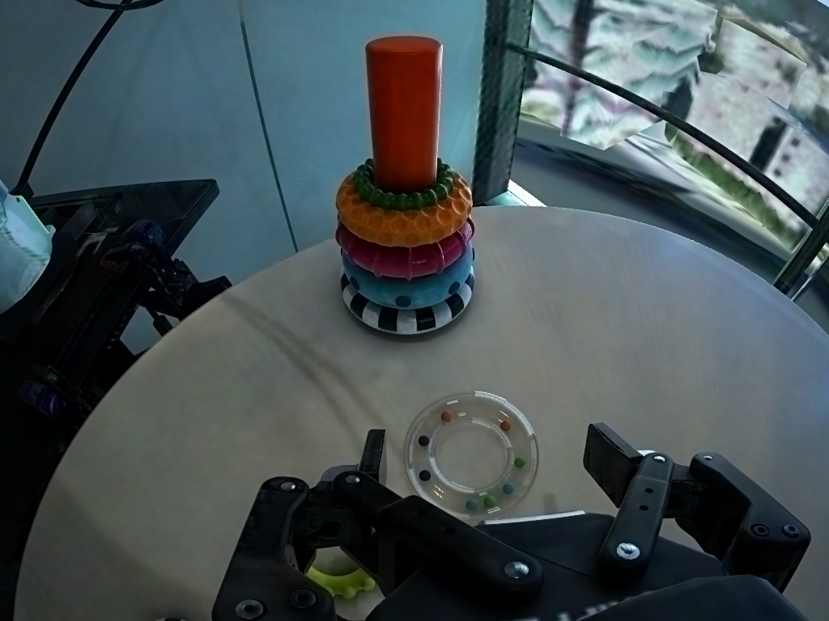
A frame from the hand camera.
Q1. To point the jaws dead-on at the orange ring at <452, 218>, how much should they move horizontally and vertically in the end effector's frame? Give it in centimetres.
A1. 0.9 centimetres left, 10.2 centimetres up

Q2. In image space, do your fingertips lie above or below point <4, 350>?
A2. Below

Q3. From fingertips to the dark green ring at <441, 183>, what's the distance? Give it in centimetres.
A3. 14.7 centimetres

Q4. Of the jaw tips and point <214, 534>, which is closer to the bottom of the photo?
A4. Point <214, 534>

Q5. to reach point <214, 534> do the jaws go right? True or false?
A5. False

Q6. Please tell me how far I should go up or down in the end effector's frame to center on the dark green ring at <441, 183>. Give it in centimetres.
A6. 12.5 centimetres up

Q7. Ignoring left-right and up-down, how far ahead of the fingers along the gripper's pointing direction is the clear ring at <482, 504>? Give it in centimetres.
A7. 2.1 centimetres

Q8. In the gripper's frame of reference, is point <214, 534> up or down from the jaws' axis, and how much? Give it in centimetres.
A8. 8.7 centimetres down

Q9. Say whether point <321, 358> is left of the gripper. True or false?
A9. True

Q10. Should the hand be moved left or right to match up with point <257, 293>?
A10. Left

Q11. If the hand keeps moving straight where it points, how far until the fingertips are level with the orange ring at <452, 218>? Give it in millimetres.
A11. 70 millimetres

